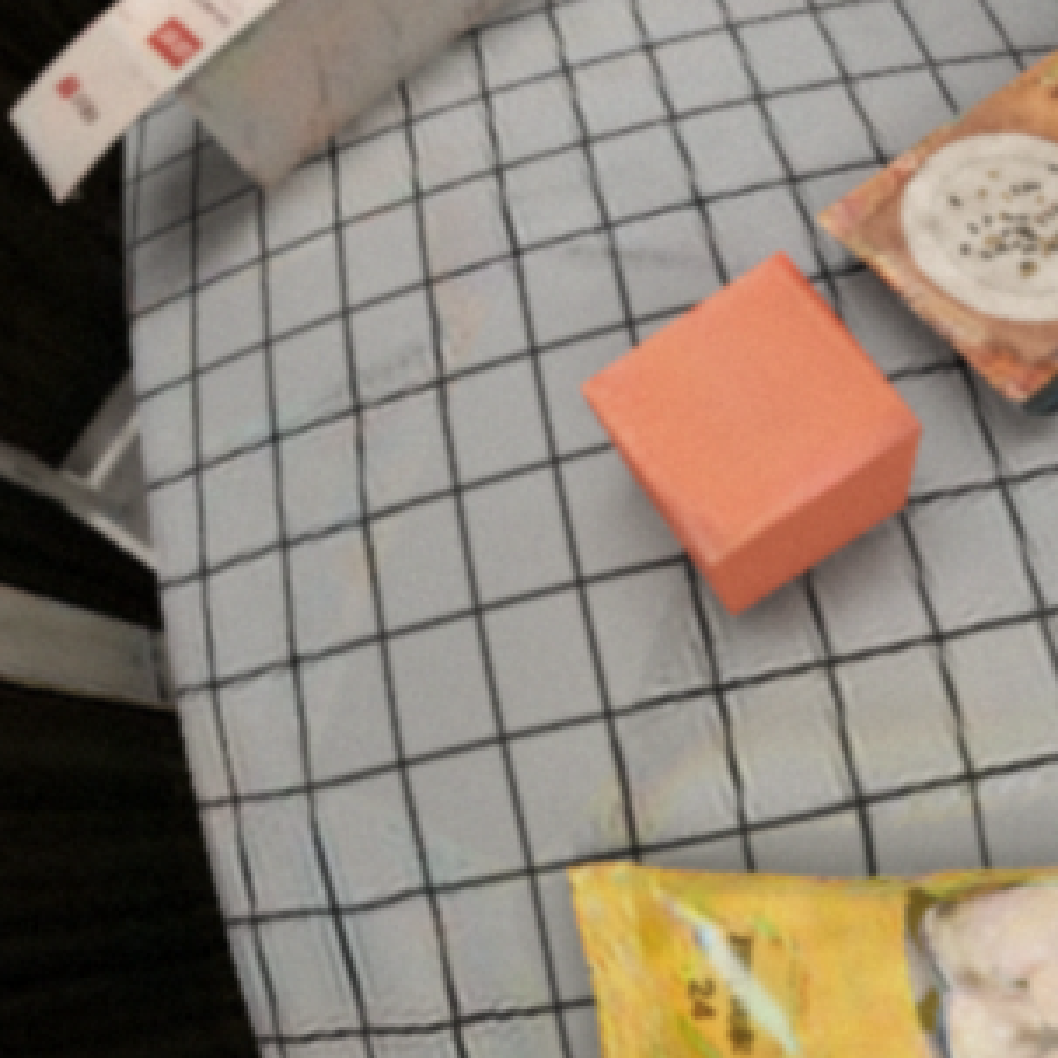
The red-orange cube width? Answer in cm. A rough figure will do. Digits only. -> 7
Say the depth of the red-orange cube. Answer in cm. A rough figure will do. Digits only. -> 26
